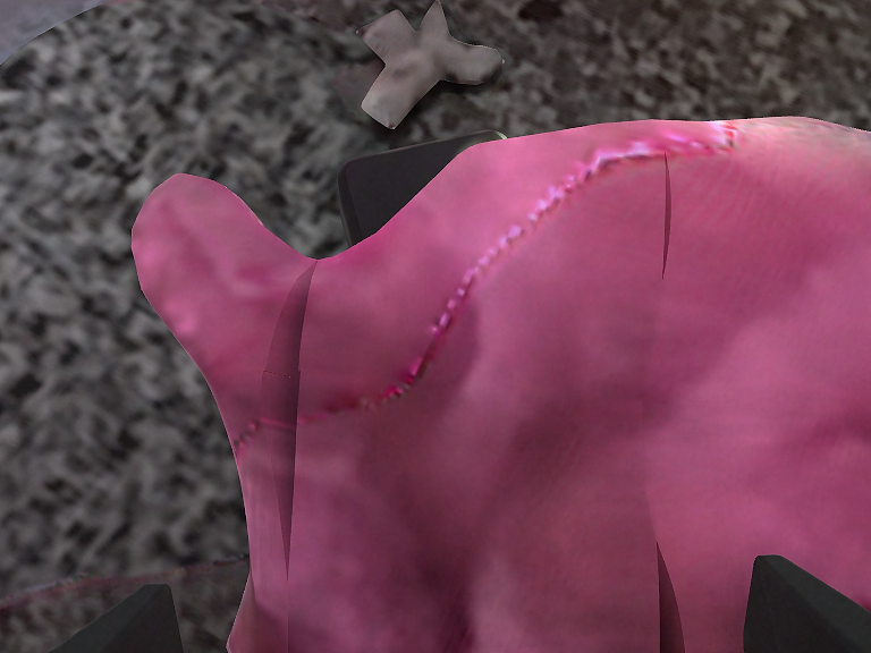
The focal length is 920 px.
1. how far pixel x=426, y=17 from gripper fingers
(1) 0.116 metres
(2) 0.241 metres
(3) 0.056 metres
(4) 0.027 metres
(2)
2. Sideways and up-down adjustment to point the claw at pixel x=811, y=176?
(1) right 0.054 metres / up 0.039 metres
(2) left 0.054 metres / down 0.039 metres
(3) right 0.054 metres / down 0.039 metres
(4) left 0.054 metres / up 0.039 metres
(1)
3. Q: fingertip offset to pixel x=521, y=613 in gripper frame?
Right 0.009 metres / down 0.014 metres / forward 0.015 metres.
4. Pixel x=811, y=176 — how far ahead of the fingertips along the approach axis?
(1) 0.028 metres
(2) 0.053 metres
(2)
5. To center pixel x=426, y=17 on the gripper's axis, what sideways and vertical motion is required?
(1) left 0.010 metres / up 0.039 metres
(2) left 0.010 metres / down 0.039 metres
(1)
